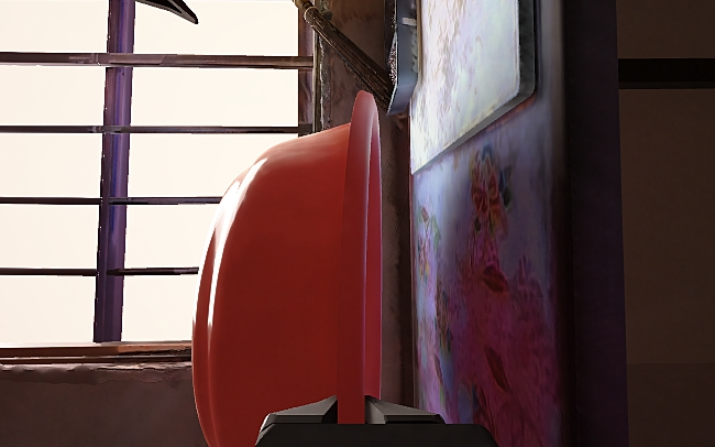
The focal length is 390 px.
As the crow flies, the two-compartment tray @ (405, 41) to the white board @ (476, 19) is 26 centimetres.
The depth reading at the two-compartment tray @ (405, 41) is 54 centimetres.
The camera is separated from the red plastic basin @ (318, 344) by 20 centimetres.
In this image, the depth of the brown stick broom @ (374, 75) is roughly 63 centimetres.
